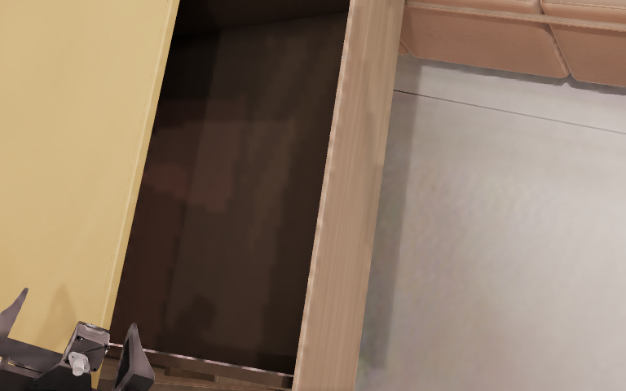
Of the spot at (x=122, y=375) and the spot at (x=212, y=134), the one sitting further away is the spot at (x=212, y=134).
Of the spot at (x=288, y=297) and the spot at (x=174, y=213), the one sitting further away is the spot at (x=174, y=213).
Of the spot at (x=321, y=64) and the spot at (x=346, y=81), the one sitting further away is the spot at (x=321, y=64).
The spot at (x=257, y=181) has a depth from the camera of 79.1 cm.
